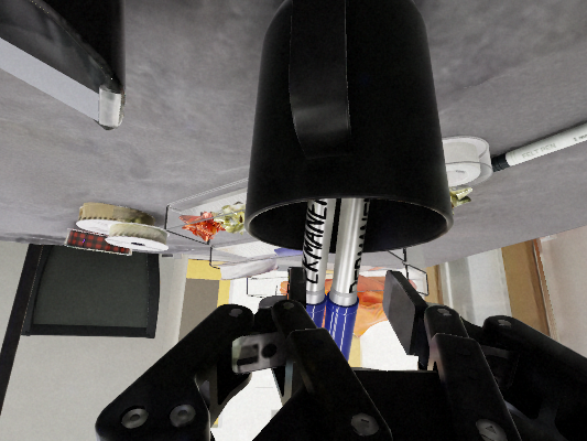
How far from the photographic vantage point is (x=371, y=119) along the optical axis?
0.109 metres

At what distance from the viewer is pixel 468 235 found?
1.717ft

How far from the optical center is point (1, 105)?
23.6cm

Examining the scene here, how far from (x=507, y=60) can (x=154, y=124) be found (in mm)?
232

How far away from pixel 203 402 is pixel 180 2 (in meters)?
0.166

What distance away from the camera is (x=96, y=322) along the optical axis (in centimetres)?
123.3

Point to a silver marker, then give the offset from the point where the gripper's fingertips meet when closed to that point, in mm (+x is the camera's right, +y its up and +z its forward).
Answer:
(345, 309), offset (1, -11, 1)

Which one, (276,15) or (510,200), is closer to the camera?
(276,15)

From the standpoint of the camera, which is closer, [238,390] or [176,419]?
[176,419]

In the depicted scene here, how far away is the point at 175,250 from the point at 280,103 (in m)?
0.630

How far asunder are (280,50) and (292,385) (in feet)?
0.399

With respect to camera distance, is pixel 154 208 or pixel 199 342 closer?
pixel 199 342

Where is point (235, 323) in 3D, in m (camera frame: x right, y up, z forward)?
(-0.019, -0.034, 0.109)

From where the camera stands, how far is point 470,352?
0.306 ft

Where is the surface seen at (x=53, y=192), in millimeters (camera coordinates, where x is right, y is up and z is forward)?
(-292, 34, 399)

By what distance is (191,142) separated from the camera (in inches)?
11.10

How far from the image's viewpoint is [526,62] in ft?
0.609

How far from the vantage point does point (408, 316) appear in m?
0.138
